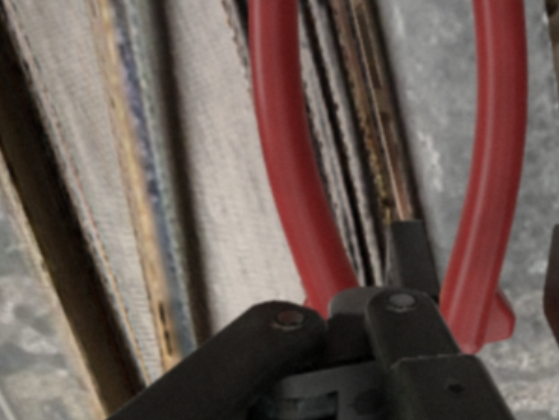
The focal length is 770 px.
<question>Depth comparison between pixel [455, 79] and pixel [309, 411]: which is farther?</question>
<answer>pixel [455, 79]</answer>
<question>Depth comparison between pixel [347, 405] and pixel [190, 294]: which is farther?</question>
<answer>pixel [190, 294]</answer>
<question>Depth comparison between pixel [438, 266] and pixel [359, 335]: which is farther?</question>
<answer>pixel [438, 266]</answer>
